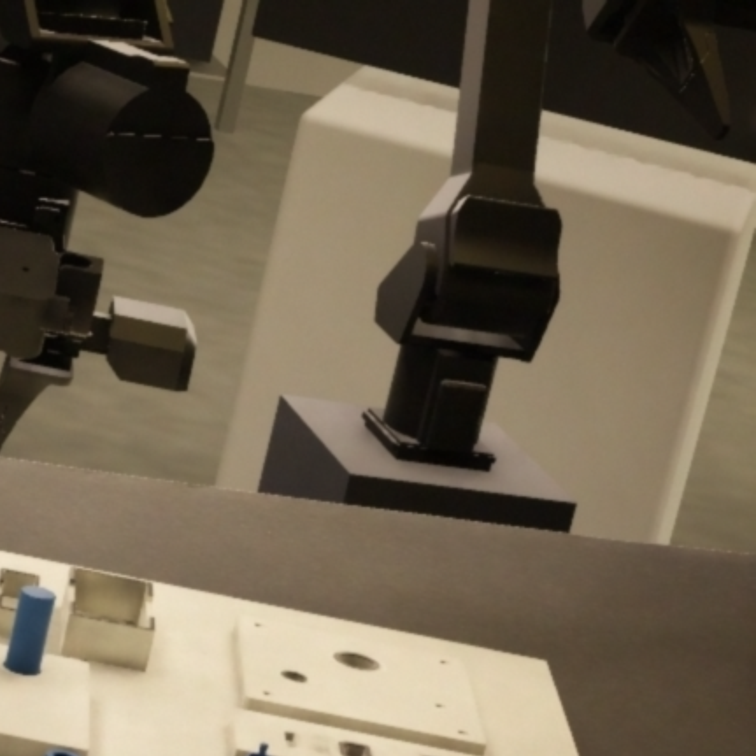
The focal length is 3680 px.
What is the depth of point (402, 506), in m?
2.086
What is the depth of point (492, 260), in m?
2.073
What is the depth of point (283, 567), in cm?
188.0
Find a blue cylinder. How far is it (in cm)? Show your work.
Position in the image: (21, 646)
Endpoints: (20, 674), (39, 588)
Size in pixels = sqrt((39 - 20)^2 + (674 - 588)^2) = 88 px
Real size ≈ 3.9 cm
Depth = focal length * real size / size in pixels = 3680 * 3.9 / 88 = 163.1 cm
